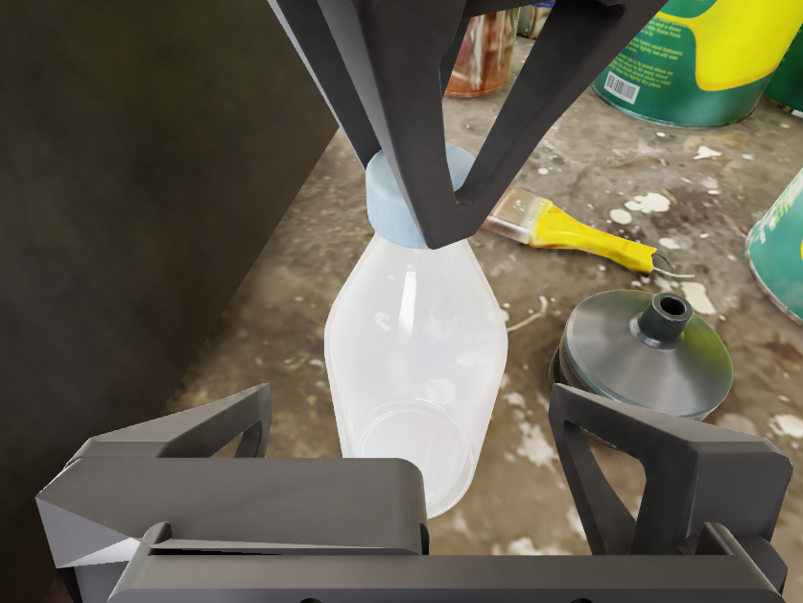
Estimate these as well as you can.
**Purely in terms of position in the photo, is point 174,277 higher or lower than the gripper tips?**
Higher

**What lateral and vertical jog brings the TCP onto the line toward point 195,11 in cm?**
Left 9.6 cm / up 13.8 cm

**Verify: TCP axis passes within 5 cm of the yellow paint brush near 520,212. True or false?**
False

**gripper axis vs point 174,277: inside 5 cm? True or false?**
False

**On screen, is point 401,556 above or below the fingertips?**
Below

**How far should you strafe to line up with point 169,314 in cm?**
Left 11.9 cm

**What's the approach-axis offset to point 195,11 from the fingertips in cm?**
Approx. 11.0 cm

